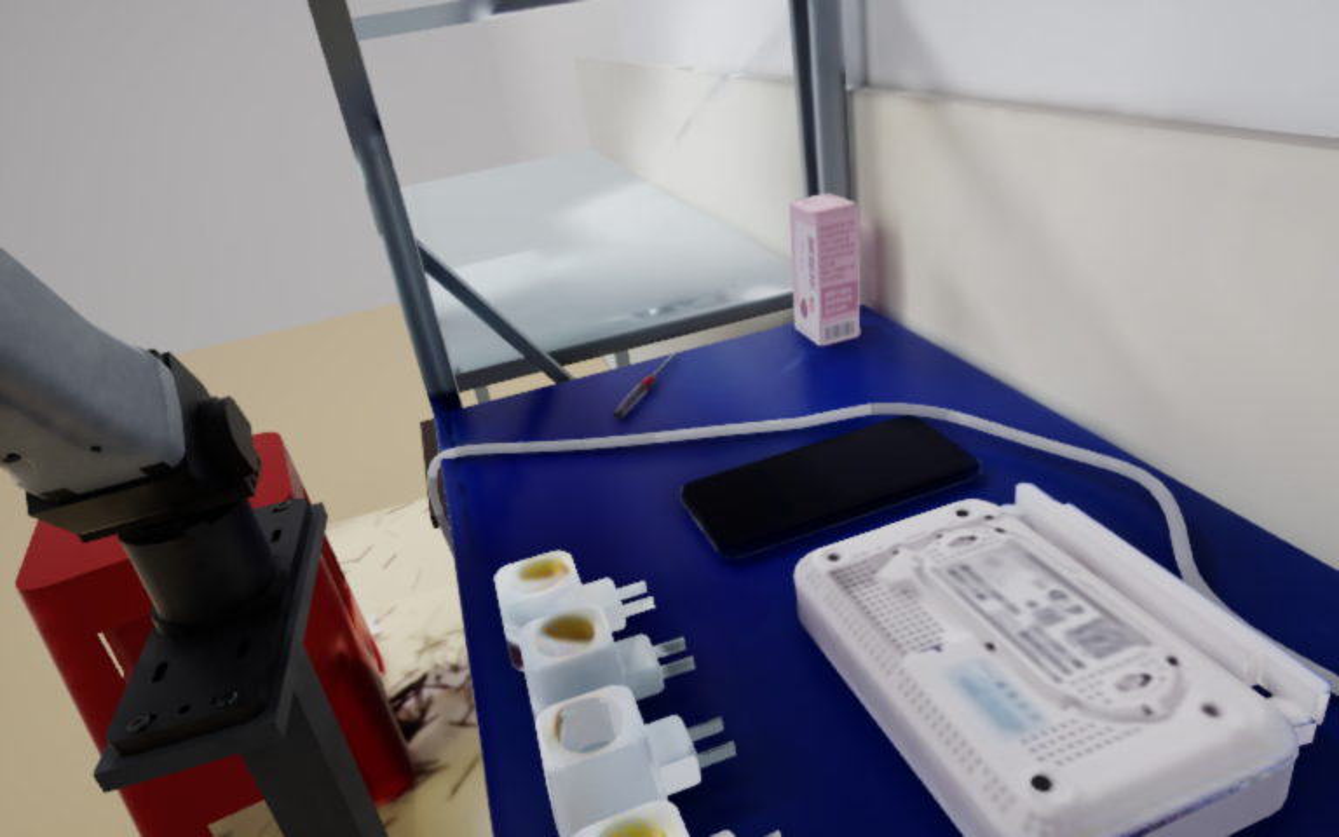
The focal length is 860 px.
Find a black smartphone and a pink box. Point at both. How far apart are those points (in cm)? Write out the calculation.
Black smartphone: pixel (811, 489), depth ≈ 51.3 cm
Pink box: pixel (815, 283), depth ≈ 70.9 cm
Gap in the image plane ≈ 15.8 cm
Depth gap = 70.9 − 51.3 = 19.6 cm
Distance = √(gap in the image plane² + depth gap²) = √(15.8² + 19.6²) = 25.2 cm
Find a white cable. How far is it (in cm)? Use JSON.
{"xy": [1160, 496], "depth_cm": 44.5}
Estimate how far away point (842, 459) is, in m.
0.54
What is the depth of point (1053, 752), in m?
0.29
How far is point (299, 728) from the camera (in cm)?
50.4
